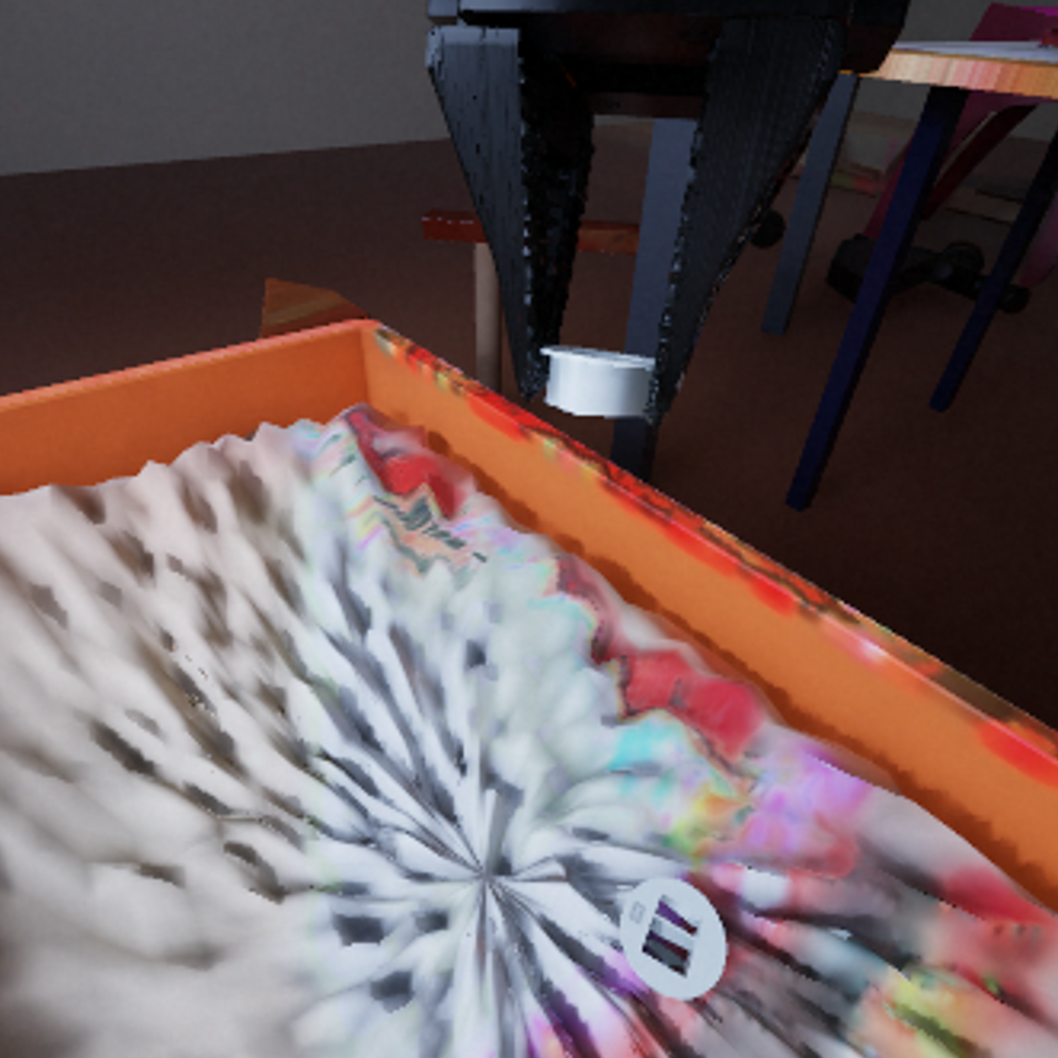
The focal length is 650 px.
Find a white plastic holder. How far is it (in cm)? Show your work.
Pixel: (698, 963)
Opposite edges: (620, 939), (725, 939)
Span in pixels = 725 - 620 = 105 px
Physical span ≈ 3.3 cm
Depth = focal length × physical span / span in pixels = 650 × 3.3 / 105 = 20.4 cm
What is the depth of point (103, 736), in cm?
25.9
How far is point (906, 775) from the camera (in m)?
0.272
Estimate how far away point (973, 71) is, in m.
0.467
